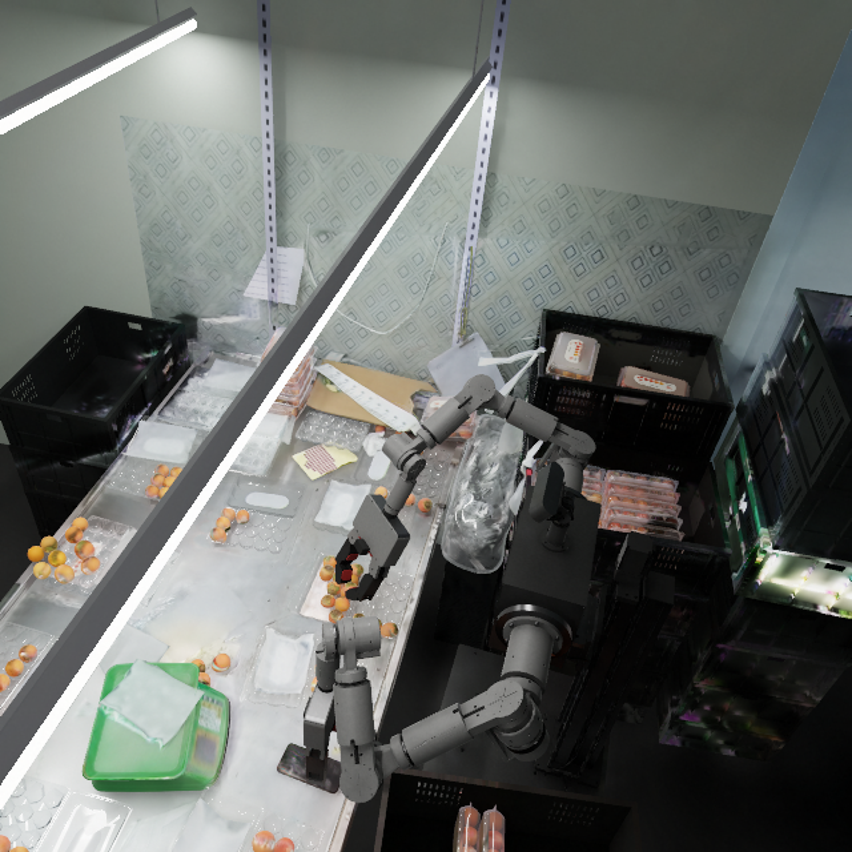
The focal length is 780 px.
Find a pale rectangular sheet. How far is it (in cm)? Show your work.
Position in the image: (168, 710)
Edge pixels: (134, 722), (168, 675)
Apparent span = sqrt((168 - 134)**2 + (722 - 675)**2) = 58 px
Real span ~ 13.3 cm
Distance = focal length * real span / apparent span = 780 * 13.3 / 58 = 178.9 cm
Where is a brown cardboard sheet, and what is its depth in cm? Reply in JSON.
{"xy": [400, 393], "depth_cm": 289.0}
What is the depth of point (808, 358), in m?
2.127
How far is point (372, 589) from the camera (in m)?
2.100
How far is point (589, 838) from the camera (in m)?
1.984
